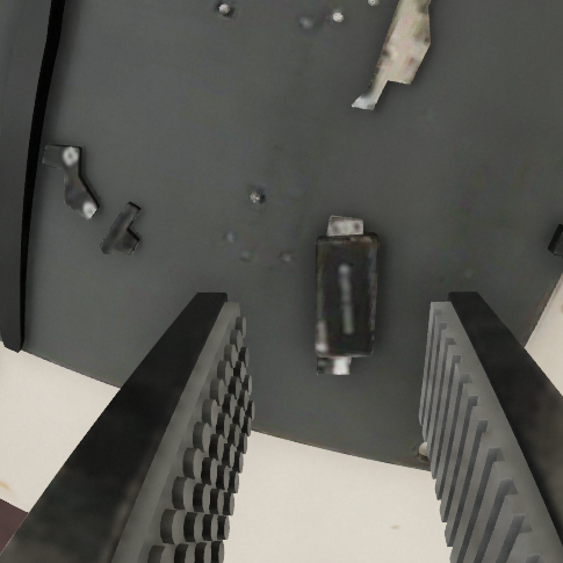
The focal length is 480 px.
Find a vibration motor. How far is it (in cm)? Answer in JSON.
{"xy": [337, 337], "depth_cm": 10.2}
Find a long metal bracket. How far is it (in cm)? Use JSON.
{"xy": [410, 16], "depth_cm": 8.0}
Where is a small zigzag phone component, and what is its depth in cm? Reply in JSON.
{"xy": [63, 153], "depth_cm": 8.9}
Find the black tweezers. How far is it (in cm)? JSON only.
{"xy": [26, 99], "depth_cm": 8.1}
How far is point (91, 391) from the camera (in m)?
0.117
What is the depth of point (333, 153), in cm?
9.1
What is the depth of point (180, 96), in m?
0.087
